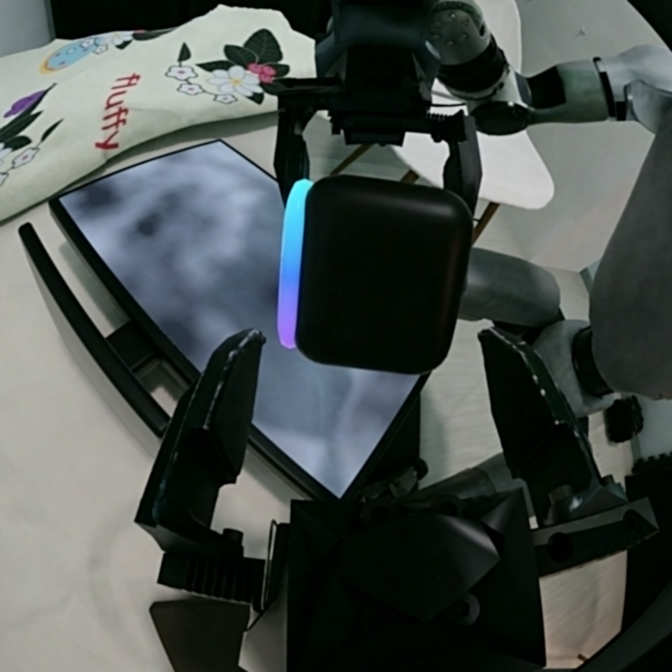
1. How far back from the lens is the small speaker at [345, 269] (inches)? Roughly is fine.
It's 5 inches away.
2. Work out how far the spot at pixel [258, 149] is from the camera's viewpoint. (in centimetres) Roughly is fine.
I'd say 43 centimetres.
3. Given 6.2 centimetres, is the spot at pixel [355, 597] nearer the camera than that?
Yes
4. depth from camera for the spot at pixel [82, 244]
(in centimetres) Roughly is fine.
Estimated at 23 centimetres.
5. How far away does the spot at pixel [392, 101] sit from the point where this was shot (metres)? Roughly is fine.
0.14 metres or so.
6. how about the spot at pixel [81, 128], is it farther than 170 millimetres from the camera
Yes
